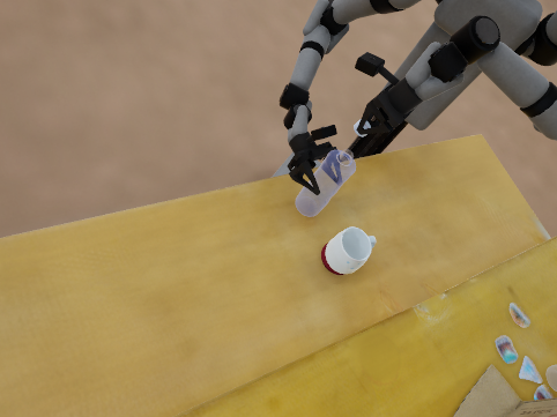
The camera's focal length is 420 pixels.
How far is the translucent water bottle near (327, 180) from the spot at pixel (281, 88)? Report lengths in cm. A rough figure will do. 156cm
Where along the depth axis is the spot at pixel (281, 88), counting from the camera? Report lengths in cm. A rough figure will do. 236cm
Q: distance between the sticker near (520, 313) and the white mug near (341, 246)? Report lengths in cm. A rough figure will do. 55cm
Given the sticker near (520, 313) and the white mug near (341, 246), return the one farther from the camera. the sticker
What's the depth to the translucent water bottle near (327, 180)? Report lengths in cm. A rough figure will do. 93cm
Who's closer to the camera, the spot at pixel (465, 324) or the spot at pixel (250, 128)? the spot at pixel (465, 324)
